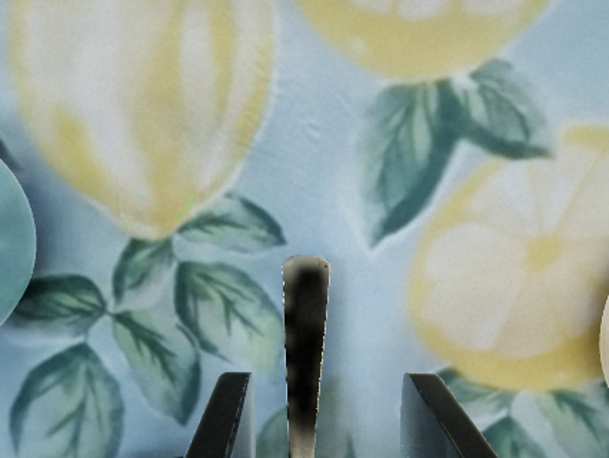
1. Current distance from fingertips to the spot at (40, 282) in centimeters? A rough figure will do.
About 9 centimeters
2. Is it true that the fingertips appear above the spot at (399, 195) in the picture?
No
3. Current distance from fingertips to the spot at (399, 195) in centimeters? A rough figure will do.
About 6 centimeters
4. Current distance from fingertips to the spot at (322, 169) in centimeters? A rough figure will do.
About 6 centimeters
